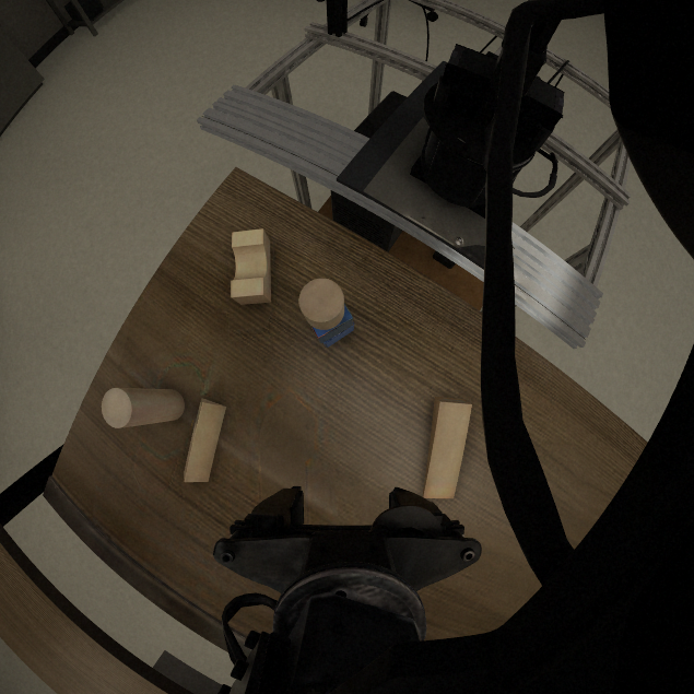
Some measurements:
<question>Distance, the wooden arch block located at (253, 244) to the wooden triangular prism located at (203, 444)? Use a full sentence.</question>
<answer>The estimated distance from the wooden triangular prism located at (203, 444) to the wooden arch block located at (253, 244) is 17.9cm.</answer>
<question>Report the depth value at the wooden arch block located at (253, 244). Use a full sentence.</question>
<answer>The range from the camera to the wooden arch block located at (253, 244) is 29.3cm.</answer>
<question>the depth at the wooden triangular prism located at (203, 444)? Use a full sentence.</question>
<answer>The wooden triangular prism located at (203, 444) has a depth from the camera of 28.9cm.</answer>
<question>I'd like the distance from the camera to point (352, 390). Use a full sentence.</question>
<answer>The camera depth at point (352, 390) is 30.9cm.</answer>
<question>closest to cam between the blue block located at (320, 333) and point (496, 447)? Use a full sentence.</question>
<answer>For the blue block located at (320, 333) versus point (496, 447), closer to the camera is point (496, 447).</answer>
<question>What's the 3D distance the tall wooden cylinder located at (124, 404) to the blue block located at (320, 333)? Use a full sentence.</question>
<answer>The vector from the tall wooden cylinder located at (124, 404) to the blue block located at (320, 333) has a length of 15.2cm.</answer>
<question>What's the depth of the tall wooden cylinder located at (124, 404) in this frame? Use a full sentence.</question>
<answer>From the lens, the tall wooden cylinder located at (124, 404) is about 21.7cm away.</answer>
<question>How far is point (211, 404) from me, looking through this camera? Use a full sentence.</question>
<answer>The camera is separated from point (211, 404) by 29.1cm.</answer>
